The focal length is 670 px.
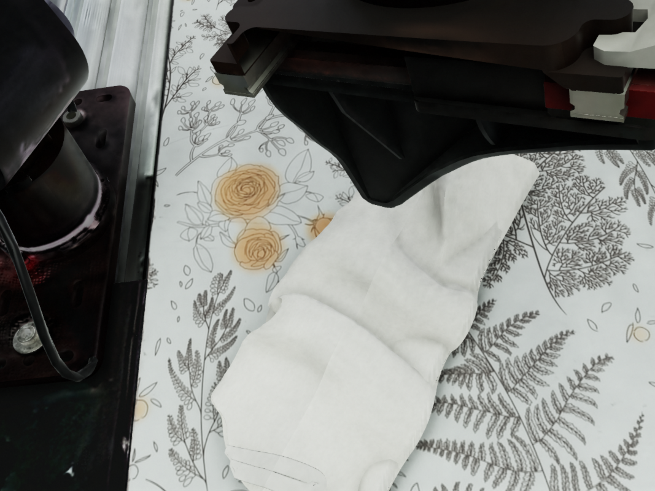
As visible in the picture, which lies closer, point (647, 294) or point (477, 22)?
point (477, 22)

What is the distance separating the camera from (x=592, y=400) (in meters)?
0.301

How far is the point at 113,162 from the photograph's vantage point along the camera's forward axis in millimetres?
398

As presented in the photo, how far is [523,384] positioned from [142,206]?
0.765ft

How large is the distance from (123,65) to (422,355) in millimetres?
301

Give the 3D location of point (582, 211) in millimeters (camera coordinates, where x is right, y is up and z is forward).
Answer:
(134, 18, 354)

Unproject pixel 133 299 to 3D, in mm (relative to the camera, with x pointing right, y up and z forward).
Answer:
(-103, -29, 354)

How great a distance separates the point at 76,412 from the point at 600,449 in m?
0.241

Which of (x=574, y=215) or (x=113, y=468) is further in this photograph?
(x=574, y=215)

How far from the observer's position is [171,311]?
35.0cm

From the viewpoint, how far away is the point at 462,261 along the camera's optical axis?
0.326m

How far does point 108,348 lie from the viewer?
0.340 metres

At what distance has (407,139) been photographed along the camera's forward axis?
7.89 inches

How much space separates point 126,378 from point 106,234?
0.085 meters

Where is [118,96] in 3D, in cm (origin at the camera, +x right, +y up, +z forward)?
(-13.5, 9.6, 42.9)

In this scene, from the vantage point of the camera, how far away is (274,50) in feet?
0.514

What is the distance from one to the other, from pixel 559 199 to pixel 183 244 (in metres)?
0.205

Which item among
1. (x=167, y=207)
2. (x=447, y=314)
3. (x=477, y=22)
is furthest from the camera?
(x=167, y=207)

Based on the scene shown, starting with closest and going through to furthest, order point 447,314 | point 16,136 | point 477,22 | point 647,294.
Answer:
point 477,22 < point 16,136 < point 447,314 < point 647,294

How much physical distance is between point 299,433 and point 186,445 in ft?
0.210

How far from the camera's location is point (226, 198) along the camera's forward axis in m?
0.386

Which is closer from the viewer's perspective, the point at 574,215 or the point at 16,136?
the point at 16,136

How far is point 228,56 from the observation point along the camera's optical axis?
151 millimetres
